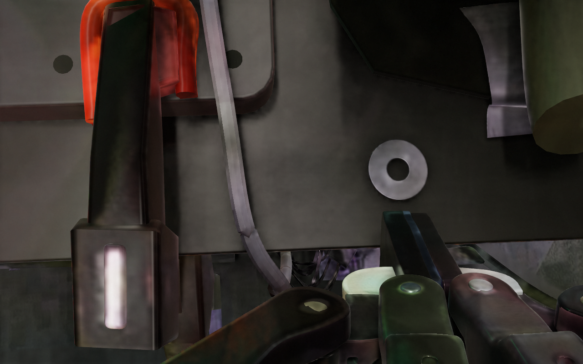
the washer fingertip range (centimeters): 5
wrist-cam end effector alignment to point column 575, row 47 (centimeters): right 5, then up 5
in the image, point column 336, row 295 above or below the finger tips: below
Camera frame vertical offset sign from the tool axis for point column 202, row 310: down
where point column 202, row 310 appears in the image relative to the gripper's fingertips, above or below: below
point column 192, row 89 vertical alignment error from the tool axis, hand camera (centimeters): up 3
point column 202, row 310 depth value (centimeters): 25
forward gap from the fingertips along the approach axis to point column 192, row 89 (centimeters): 4
